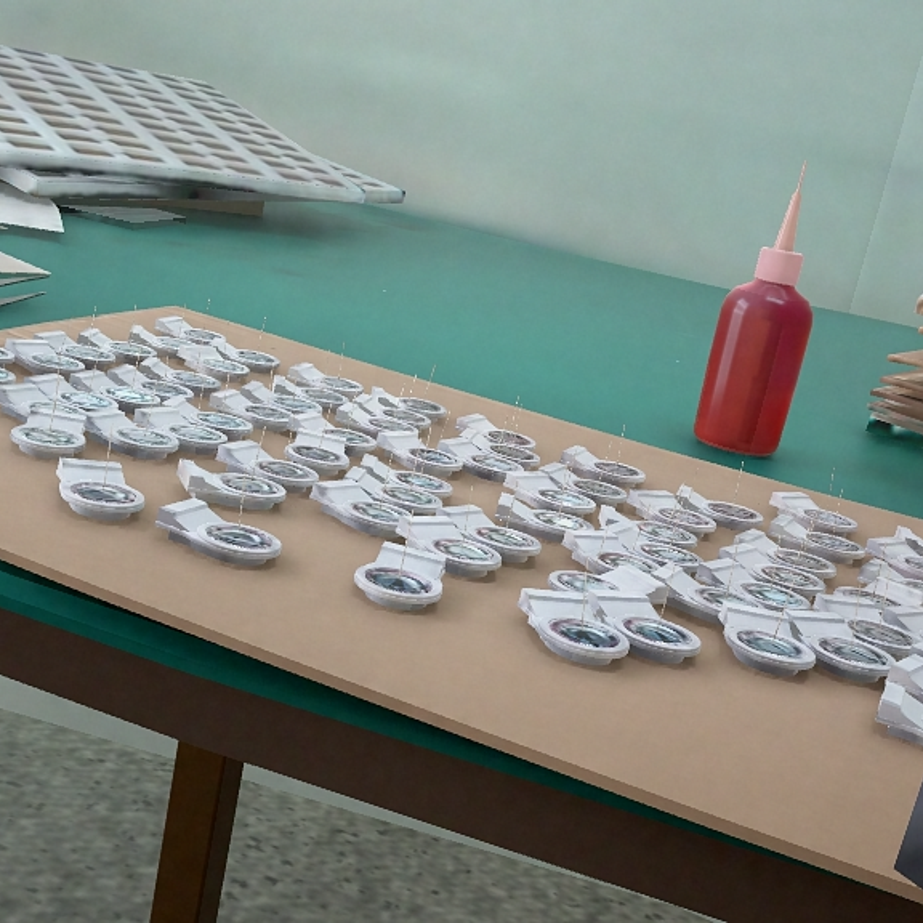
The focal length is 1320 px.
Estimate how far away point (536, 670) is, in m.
0.283
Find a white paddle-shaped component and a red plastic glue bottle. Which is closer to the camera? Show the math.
White paddle-shaped component: at (906, 712), depth ≈ 28.5 cm
Red plastic glue bottle: at (760, 326), depth ≈ 56.3 cm
Compare the depths: 28.5 < 56.3
Closer: white paddle-shaped component
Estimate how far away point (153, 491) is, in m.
0.357
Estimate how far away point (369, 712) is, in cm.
26.8
